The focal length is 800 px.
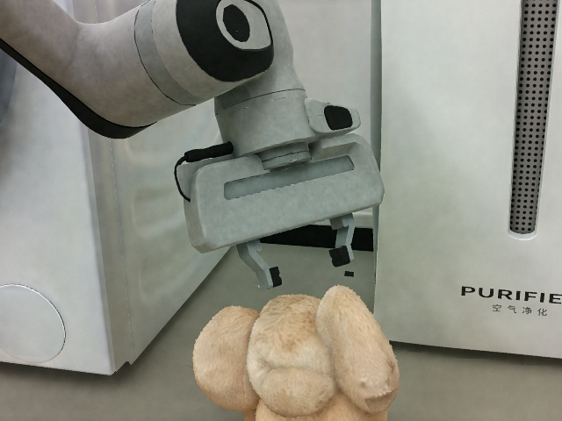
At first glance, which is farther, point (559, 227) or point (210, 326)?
point (559, 227)

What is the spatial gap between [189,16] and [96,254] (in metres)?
0.373

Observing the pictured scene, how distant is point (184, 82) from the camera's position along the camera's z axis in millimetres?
647

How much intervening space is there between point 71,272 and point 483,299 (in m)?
0.492

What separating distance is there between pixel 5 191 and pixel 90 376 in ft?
0.867

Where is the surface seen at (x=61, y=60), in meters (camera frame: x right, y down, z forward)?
(-0.181, -0.124, 0.663)

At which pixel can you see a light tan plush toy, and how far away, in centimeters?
[336,359], 72.8 centimeters

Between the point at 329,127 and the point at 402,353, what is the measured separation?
1.347ft

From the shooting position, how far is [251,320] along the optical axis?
0.785m

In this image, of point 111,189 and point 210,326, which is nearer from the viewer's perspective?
point 210,326

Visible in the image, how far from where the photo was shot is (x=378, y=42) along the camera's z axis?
36.67 inches

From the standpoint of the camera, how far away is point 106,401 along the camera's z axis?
96.0cm

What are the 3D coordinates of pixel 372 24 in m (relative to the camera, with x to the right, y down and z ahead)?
(0.107, -0.216, 0.930)

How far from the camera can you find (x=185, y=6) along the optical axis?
0.629 meters

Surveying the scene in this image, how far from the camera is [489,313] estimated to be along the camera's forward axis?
978 mm

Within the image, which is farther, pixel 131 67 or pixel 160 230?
pixel 160 230

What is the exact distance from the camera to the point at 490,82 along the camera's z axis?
0.870 m

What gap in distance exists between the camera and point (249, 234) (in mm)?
705
